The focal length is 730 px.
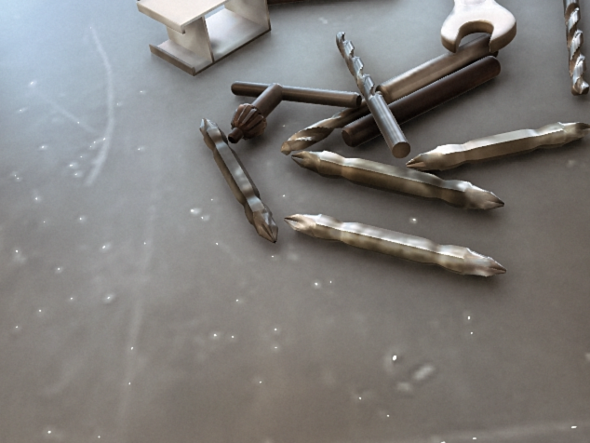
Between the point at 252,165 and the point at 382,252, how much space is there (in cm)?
6.2

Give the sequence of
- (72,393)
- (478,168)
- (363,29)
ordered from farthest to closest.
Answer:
(363,29)
(478,168)
(72,393)

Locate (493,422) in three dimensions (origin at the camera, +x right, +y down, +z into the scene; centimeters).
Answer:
(4.7, 4.8, 17.3)

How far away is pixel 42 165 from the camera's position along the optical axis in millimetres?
262

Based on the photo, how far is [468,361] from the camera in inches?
7.29

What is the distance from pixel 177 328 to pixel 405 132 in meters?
0.104

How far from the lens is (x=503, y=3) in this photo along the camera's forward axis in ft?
0.991

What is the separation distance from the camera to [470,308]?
7.74 inches

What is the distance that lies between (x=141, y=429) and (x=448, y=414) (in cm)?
7.6

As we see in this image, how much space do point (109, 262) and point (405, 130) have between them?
0.108m

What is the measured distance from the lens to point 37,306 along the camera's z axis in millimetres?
215

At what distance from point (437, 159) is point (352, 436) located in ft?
0.316

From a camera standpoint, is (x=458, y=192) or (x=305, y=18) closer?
(x=458, y=192)

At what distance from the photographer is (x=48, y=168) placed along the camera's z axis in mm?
260

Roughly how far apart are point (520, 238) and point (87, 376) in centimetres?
12.8

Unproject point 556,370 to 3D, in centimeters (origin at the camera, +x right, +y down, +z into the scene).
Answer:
(6.5, 3.7, 18.0)

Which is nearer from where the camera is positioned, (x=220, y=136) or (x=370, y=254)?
(x=370, y=254)

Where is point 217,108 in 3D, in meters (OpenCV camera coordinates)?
(-0.029, -0.042, 0.273)

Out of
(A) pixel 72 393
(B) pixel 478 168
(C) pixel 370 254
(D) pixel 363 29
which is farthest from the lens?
(D) pixel 363 29

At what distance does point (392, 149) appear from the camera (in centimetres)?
21.7

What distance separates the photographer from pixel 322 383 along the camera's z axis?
7.32 inches

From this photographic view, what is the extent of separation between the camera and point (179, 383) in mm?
191

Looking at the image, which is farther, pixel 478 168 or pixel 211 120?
pixel 211 120
